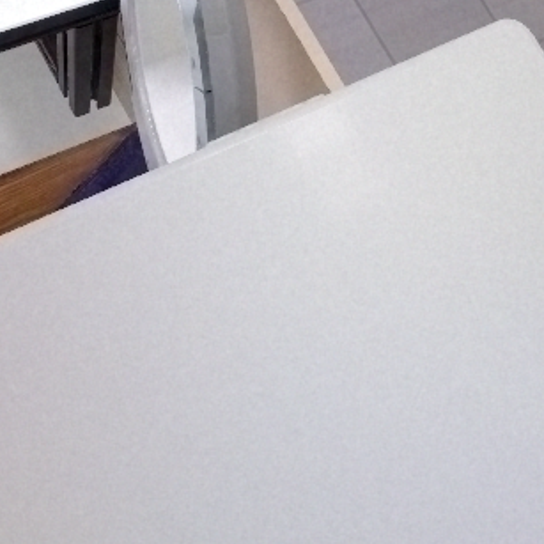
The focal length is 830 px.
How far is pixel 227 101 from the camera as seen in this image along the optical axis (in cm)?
40.6

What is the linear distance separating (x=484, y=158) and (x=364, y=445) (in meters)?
0.089

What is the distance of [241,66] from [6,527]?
0.271 meters

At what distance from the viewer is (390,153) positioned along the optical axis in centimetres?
22.8

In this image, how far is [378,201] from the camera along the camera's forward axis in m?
0.223

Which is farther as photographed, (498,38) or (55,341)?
(498,38)

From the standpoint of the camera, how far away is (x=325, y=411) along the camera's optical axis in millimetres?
206

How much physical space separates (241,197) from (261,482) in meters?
0.070

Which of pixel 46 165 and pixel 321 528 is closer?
pixel 321 528

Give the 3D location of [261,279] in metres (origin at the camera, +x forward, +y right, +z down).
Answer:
(0.211, -0.002, 0.002)

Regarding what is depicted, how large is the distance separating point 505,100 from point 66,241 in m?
0.132

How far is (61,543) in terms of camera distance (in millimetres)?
187

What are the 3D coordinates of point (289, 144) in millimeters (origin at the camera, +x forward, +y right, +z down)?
(222, 5, -34)

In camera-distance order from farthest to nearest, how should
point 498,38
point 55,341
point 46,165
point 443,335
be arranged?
1. point 46,165
2. point 498,38
3. point 443,335
4. point 55,341

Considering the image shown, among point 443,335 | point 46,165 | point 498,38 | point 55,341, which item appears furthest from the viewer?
point 46,165

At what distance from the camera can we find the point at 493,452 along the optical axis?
0.696 feet

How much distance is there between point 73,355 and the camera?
19.7 centimetres

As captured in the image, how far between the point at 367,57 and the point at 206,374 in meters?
1.699

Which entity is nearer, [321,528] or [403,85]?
[321,528]

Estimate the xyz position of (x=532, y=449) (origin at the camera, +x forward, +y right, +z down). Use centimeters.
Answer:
(21.5, 6.8, 4.6)

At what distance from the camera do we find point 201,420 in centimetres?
19.9

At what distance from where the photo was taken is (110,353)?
199 millimetres

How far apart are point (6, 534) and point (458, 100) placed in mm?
160
